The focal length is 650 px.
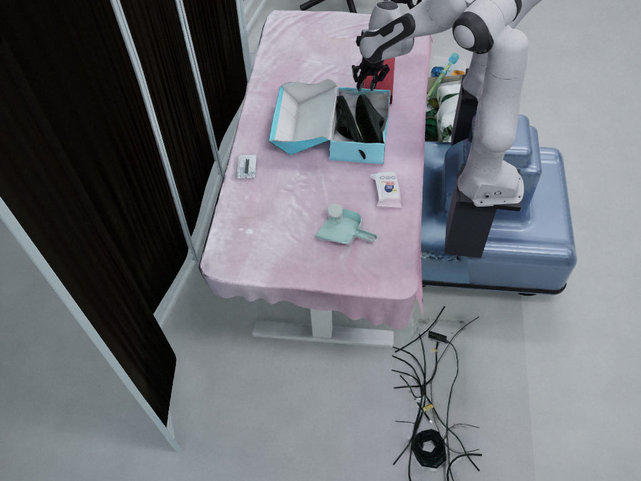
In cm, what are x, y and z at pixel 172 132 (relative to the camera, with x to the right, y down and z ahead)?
(-56.6, -41.3, 248.7)

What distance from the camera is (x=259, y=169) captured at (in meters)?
2.345

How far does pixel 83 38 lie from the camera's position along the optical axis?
1.777 m

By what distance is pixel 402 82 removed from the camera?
257.3 cm

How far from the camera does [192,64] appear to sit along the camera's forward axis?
265.6 cm

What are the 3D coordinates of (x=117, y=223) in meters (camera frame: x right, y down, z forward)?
(-0.698, -0.059, 2.233)

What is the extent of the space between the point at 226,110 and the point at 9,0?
5.564 feet

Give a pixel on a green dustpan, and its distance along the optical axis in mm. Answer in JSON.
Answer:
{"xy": [350, 230], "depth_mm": 2175}

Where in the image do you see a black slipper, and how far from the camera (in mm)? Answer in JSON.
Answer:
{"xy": [366, 110], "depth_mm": 2353}

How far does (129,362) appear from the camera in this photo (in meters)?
2.024

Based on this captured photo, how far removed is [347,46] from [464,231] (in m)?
0.942

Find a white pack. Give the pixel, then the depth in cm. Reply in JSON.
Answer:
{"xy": [385, 191], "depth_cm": 222.0}

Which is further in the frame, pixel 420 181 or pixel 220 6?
pixel 220 6

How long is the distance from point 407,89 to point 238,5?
101.2 centimetres

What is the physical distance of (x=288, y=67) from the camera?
264.5 centimetres

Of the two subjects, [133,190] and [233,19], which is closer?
[133,190]

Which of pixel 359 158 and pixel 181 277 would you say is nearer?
pixel 359 158

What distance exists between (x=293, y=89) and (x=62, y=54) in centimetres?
95.0

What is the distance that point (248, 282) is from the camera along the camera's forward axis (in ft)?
6.824

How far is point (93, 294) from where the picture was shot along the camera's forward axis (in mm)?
1744
